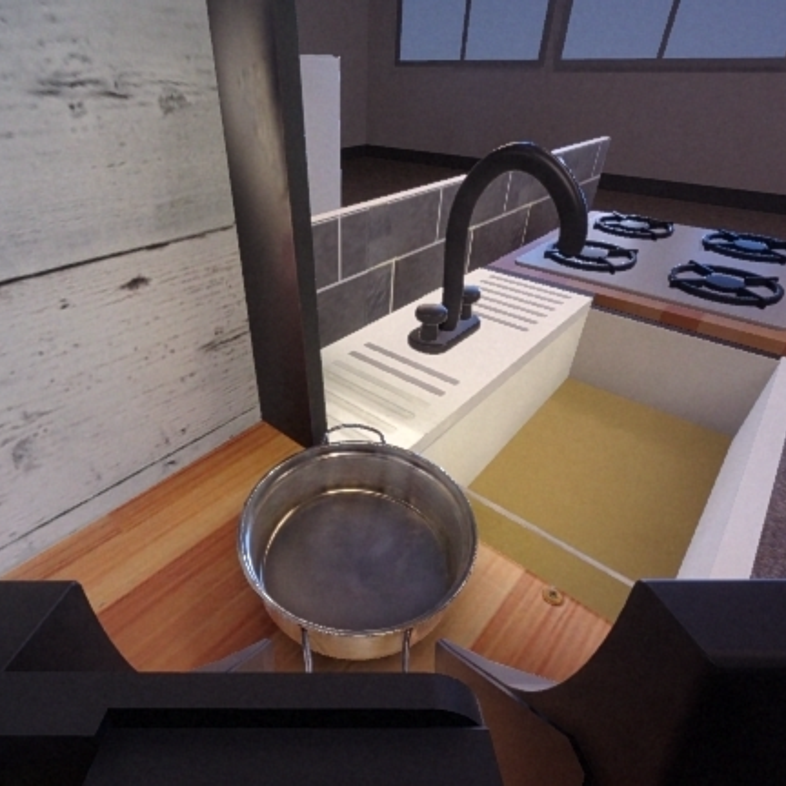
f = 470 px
Prompt: Determine whether the gripper is lined up with the silver metal vessel at (310,532) to a tolerance of 1.7 inches.
Response: yes

Prompt: The spot at (324,663), left of the hand or right of it? Tell me briefly.
Response: Left, as far as I can tell.

Prompt: how far left-right is the spot at (606,301) relative to the hand
Tell me briefly.
Response: 9.6 inches to the right, roughly.

Prompt: is it lined up with the spot at (366,586) within 1.3 inches or not
Response: yes

Prompt: For this image, determine the depth of the silver metal vessel at (310,532). Tell me briefly.
Response: Roughly 8.8 inches from the viewpoint.

Prompt: In the gripper frame, how far must I translate up or down so I'm aligned with the spot at (324,663)? Tell me briefly.
Response: It's 1.1 inches down.

Prompt: Tell me how much farther the gripper must advance to line up with the spot at (366,586). Tell me briefly.
Response: 1.9 inches.

Prompt: how far in front of the tool tip is the spot at (324,663), along the approach
Tell me briefly.
Response: It's 0.7 inches.

